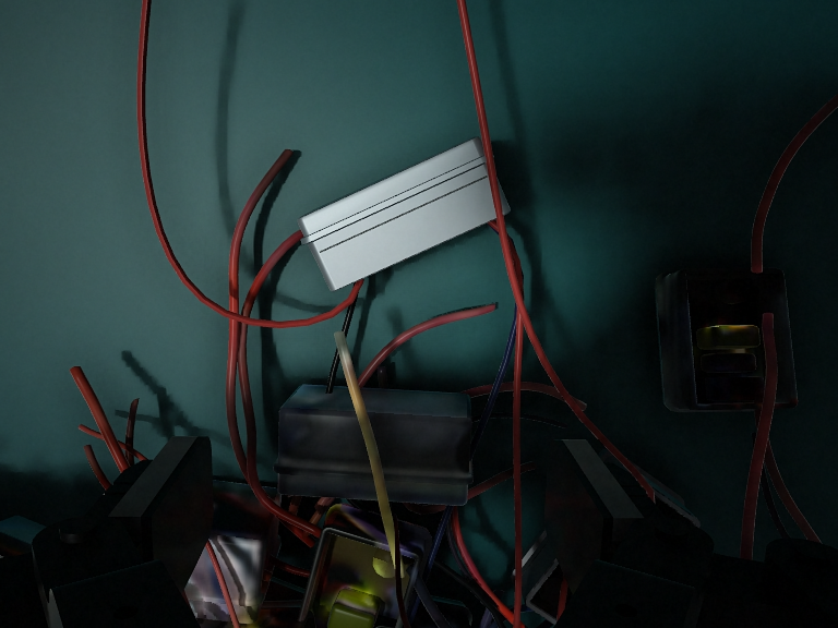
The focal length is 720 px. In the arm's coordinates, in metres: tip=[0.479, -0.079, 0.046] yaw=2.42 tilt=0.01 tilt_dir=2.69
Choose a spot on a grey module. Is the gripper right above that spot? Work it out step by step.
Grey module: at (422, 454)
Where the gripper would land: (381, 455)
Gap right in the image: about 0.009 m
Gap up in the image: about 0.001 m
Image right, in the arm's axes = (cos(yaw), sin(yaw)) = (cos(2.42), sin(2.42)) = (-0.751, 0.661)
Image up, in the arm's axes = (-sin(yaw), cos(yaw)) = (-0.661, -0.751)
Move = gap right * image right + gap up * image up = 0.009 * (-0.751, 0.661) + 0.001 * (-0.661, -0.751) = (-0.007, 0.005) m
New position = tip + move = (0.479, -0.079) + (-0.007, 0.005) = (0.472, -0.074) m
Distance to move = sqrt((-0.007)^2 + 0.005^2) = 0.009 m
Lined up (within 0.02 m)? 0.009 < 0.02, so yes
